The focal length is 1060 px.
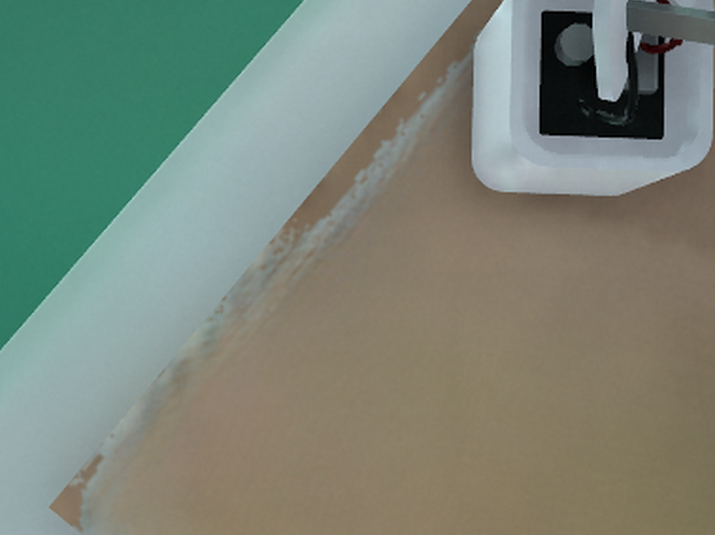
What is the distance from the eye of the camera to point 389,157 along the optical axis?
0.192 m

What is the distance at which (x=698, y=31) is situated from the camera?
142 mm

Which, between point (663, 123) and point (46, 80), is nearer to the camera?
point (663, 123)

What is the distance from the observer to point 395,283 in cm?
19.1

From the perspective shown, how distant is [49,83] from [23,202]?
23 mm

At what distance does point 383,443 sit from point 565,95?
0.224ft

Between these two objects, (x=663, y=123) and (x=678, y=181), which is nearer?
(x=663, y=123)

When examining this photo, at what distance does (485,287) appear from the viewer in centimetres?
19.2

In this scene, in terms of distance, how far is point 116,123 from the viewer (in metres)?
0.201

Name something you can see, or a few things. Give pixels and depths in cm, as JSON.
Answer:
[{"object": "white plug housing", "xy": [593, 66], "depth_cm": 16.9}]

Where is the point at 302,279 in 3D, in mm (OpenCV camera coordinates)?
(-10, 2, 189)

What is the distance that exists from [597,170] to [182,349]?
77 millimetres

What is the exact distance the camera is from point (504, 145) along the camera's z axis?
16.8 centimetres

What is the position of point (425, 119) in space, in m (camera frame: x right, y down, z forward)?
(0.012, -0.027, 0.193)

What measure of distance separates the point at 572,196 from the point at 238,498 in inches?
3.20

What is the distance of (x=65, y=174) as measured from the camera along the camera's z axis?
0.656 ft

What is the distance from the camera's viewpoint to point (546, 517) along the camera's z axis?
0.626 ft
